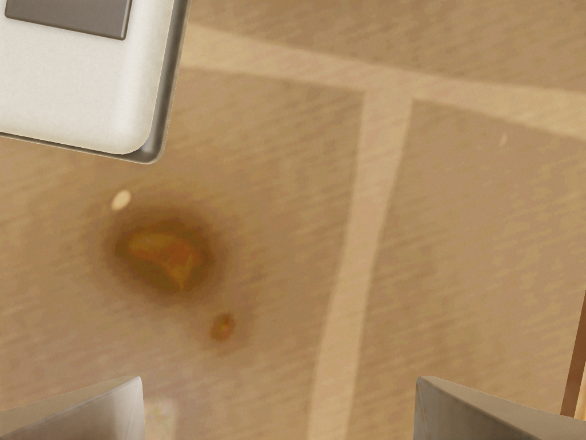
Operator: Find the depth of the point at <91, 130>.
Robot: about 83.4 cm
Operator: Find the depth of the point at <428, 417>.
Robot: about 9.8 cm
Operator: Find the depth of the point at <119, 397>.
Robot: about 9.4 cm
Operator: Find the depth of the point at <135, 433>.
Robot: about 10.4 cm
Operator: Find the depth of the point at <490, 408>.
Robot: about 7.6 cm
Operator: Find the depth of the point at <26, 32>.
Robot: about 82.3 cm
